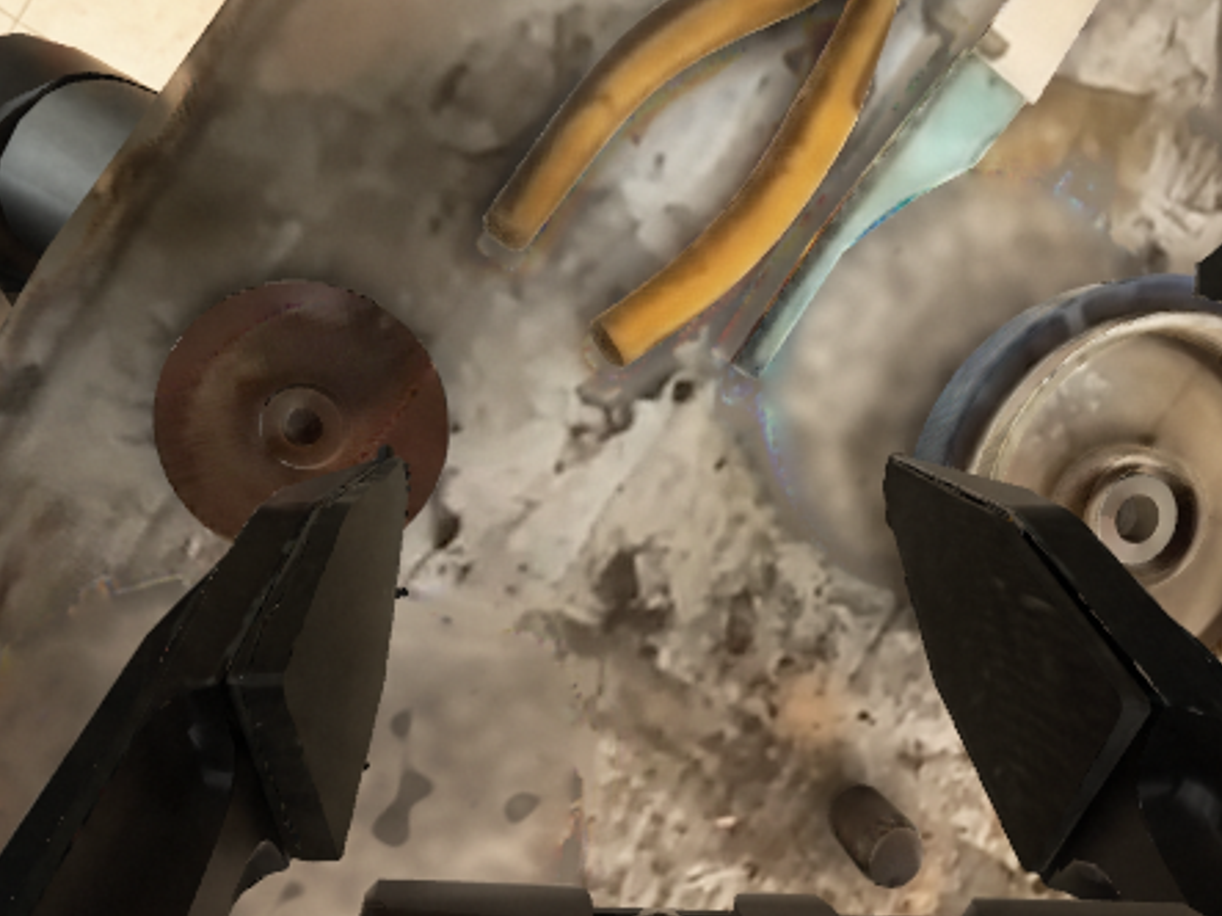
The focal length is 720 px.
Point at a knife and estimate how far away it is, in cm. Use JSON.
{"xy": [1027, 67], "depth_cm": 16.5}
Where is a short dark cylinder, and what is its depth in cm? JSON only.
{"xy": [864, 837], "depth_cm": 16.9}
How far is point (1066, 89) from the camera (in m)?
0.17
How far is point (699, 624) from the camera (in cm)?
17.3
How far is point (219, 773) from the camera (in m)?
0.06
